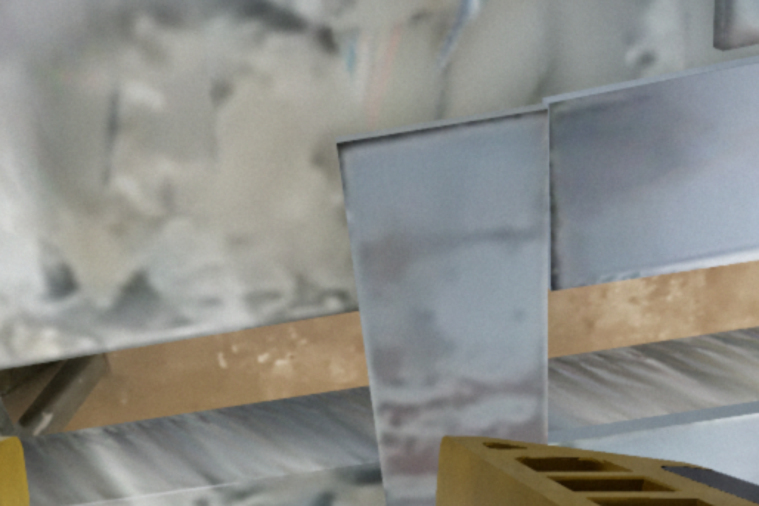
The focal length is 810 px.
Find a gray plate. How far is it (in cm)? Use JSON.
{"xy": [462, 313], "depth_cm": 18.1}
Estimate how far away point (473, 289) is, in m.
0.179
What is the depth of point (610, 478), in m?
0.092
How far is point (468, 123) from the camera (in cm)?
16.2
